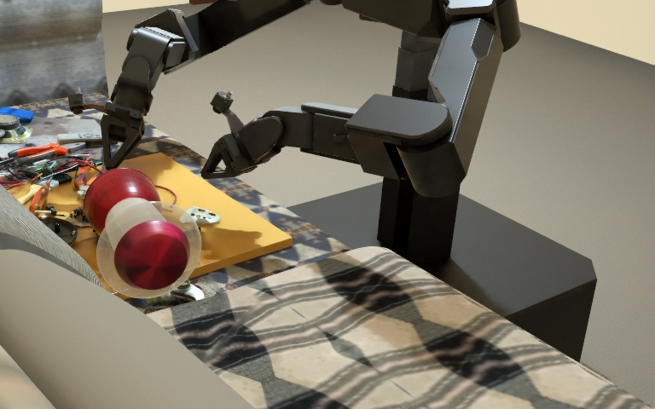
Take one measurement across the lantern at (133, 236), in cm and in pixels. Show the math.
True size ≈ 14.3 cm
Endpoints: (100, 273), (165, 202)
Size in the image = sqrt((165 - 100)^2 + (273 - 202)^2) = 96 px
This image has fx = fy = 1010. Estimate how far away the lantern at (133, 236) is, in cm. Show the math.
Distance = focal length * true size / size in the image = 1010 * 14.3 / 96 = 150.4 cm
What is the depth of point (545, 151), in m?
3.446
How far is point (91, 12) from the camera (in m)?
2.328
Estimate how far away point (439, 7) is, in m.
1.748
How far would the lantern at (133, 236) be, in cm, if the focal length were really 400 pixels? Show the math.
Distance = focal length * true size / size in the image = 400 * 14.3 / 96 = 59.6 cm
